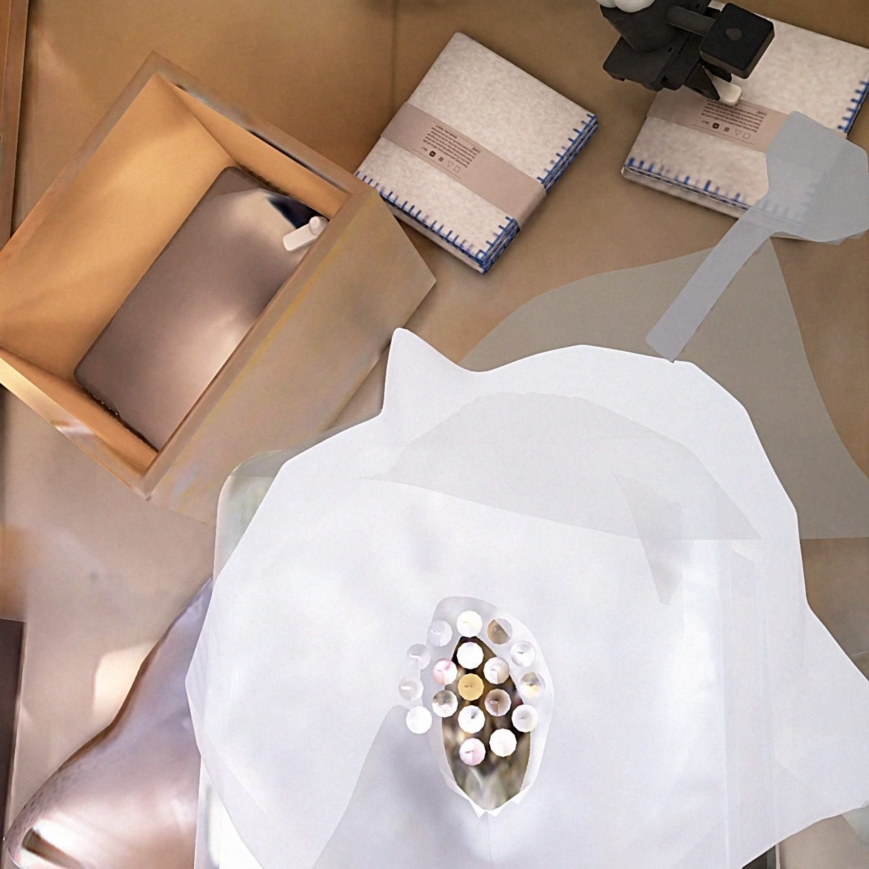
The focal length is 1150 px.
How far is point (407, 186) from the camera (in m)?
1.086
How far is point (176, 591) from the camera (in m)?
1.080
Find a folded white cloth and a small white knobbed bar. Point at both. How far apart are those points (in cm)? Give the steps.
Folded white cloth: at (481, 123), depth ≈ 108.1 cm
Small white knobbed bar: at (297, 239), depth ≈ 105.5 cm
Difference across the image ≈ 20.4 cm
Depth difference = 108.1 - 105.5 = 2.6 cm
Straight-line distance = √(difference across the image² + depth difference²) = √(20.4² + 2.6²) = 20.6 cm
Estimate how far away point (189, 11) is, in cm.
123.0
